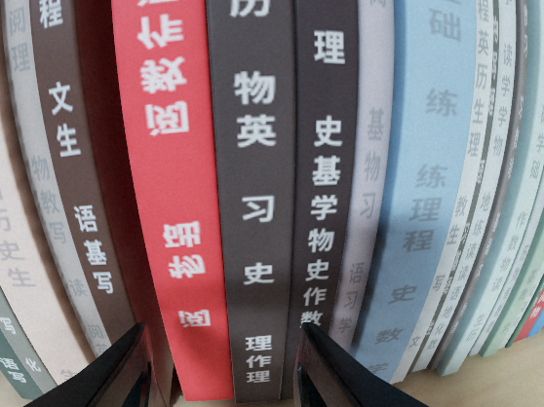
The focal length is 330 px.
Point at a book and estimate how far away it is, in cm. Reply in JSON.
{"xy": [260, 65], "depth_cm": 7.6}
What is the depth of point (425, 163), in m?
0.084
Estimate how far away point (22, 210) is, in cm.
8.5
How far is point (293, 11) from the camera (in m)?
0.070
